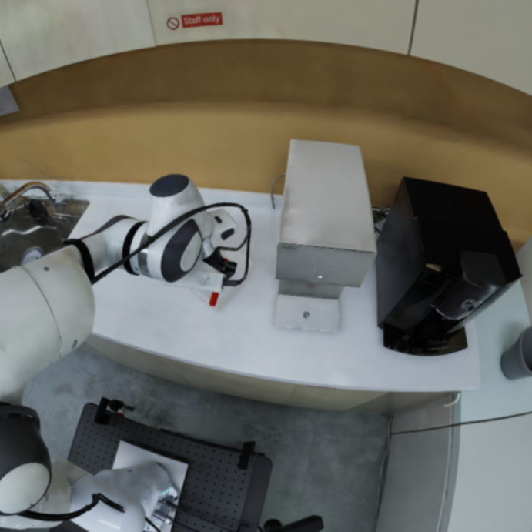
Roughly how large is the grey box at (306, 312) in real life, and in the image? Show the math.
Real size ≈ 18.4 cm
Edges: (274, 309), (339, 316)
Size in the image = √((339 − 274)² + (316 − 309)²) = 65 px
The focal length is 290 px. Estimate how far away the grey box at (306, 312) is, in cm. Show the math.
Depth = focal length × real size ÷ size in the image = 290 × 18.4 ÷ 65 = 82.1 cm
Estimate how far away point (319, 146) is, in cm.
67.2
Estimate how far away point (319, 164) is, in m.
0.63
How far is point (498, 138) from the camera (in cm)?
63.2
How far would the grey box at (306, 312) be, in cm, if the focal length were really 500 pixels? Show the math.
Depth = focal length × real size ÷ size in the image = 500 × 18.4 ÷ 65 = 141.5 cm
